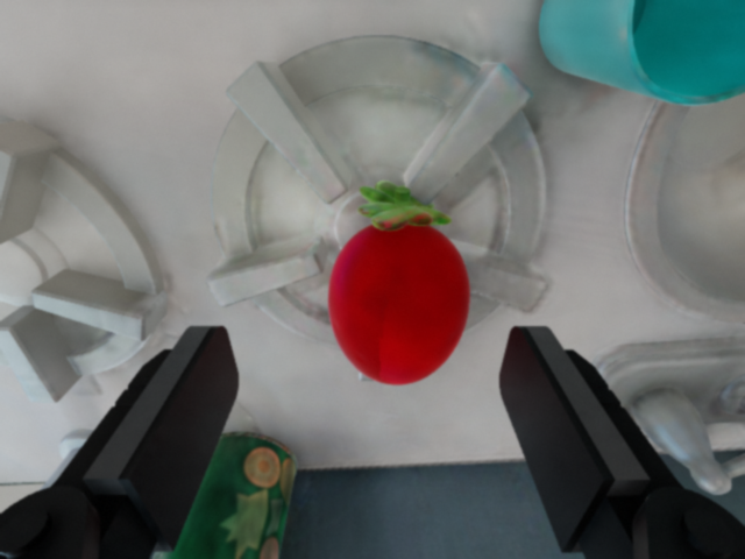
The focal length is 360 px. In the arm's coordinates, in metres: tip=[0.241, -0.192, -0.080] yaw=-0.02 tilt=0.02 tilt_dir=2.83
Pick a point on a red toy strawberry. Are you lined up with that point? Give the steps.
Red toy strawberry: pixel (376, 318)
Where the gripper would land: (370, 313)
Gap right in the image ≈ 0.001 m
Gap up in the image ≈ 0.000 m
Image right, in the arm's axes = (cos(yaw), sin(yaw)) = (cos(-0.02), sin(-0.02)) = (1.000, -0.020)
Image up, in the arm's axes = (-sin(yaw), cos(yaw)) = (0.020, 1.000)
Move = gap right × image right + gap up × image up = 0.001 × (1.000, -0.020) + 0.000 × (0.020, 1.000) = (0.001, 0.000) m
Target = tip + move = (0.241, -0.192) + (0.001, 0.000) = (0.242, -0.192) m
Distance to move = √(0.001² + 0.000²) = 0.001 m
Lined up (within 0.02 m)? 0.001 < 0.02, so yes
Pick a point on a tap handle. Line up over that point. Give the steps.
Tap handle: pixel (679, 441)
Where the gripper would land: (370, 313)
Gap right in the image ≈ 0.141 m
Gap up in the image ≈ -0.088 m
Image right, in the arm's axes = (cos(yaw), sin(yaw)) = (cos(-0.02), sin(-0.02)) = (1.000, -0.020)
Image up, in the arm's axes = (-sin(yaw), cos(yaw)) = (0.020, 1.000)
Move = gap right × image right + gap up × image up = 0.141 × (1.000, -0.020) + (-0.088) × (0.020, 1.000) = (0.139, -0.091) m
Target = tip + move = (0.241, -0.192) + (0.139, -0.091) = (0.380, -0.283) m
Distance to move = √(0.139² + (-0.091)²) = 0.166 m
Lined up already (within 0.02 m)? 0.166 ≥ 0.02, so no
